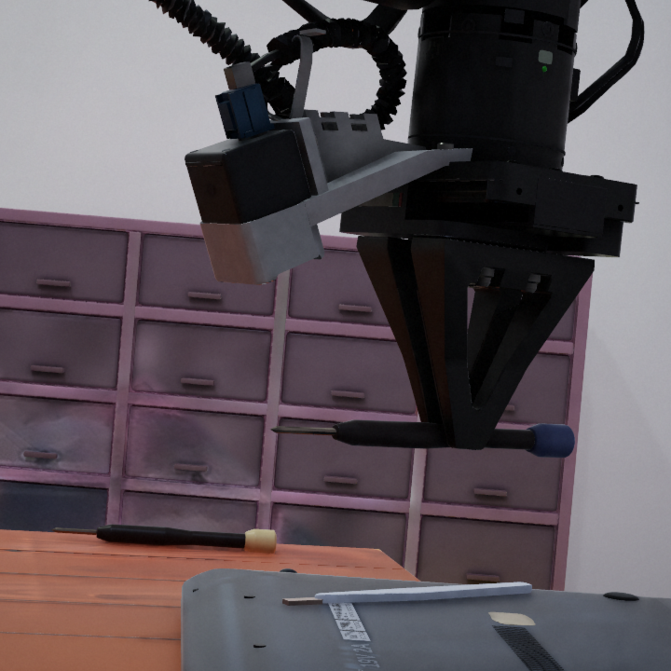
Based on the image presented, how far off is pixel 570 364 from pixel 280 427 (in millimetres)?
1951

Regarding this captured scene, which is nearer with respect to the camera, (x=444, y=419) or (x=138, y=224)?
(x=444, y=419)

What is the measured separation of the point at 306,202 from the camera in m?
0.58

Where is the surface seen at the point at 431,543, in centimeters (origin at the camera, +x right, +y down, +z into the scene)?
(13.9, 30.1, 251.0)

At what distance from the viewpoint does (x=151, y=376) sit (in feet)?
8.20

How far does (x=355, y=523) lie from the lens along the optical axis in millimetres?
2508

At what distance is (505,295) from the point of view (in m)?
0.65

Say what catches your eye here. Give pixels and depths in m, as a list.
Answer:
- small black handled screwdriver (381, 437): 0.612 m

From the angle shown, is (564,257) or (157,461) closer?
(564,257)

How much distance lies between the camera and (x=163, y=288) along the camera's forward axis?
2494mm

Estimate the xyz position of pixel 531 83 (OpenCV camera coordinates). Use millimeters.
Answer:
(69, -88, 608)

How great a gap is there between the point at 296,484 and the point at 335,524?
0.266ft

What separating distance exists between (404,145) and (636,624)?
198 mm

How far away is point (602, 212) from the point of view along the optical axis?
1.964ft

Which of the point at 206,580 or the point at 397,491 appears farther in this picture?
the point at 397,491

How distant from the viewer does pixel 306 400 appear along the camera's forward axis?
2501mm

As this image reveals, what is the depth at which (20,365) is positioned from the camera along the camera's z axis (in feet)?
8.19

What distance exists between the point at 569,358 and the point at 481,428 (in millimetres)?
1896
